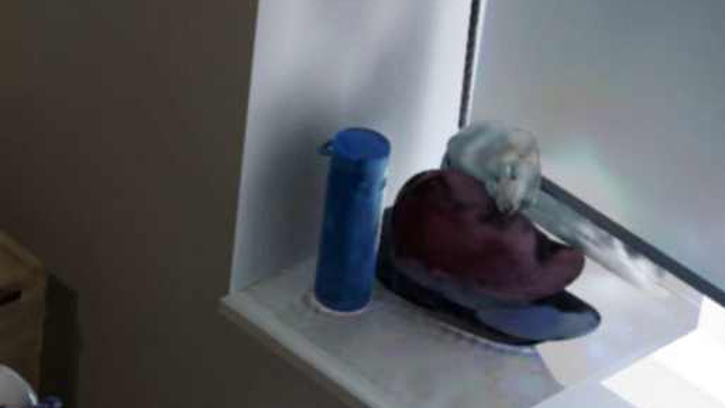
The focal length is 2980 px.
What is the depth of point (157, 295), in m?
3.641
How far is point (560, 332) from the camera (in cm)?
349.9
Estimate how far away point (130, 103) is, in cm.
355.1
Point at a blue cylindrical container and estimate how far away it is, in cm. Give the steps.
Position in the image: (358, 232)
Opposite edges: (321, 218), (382, 220)
Apparent size = √((382 − 321)² + (220 − 218)²) = 61 px
Physical size ≈ 7.1 cm
Depth = focal length × physical size / apparent size = 2980 × 7.1 / 61 = 346.9 cm
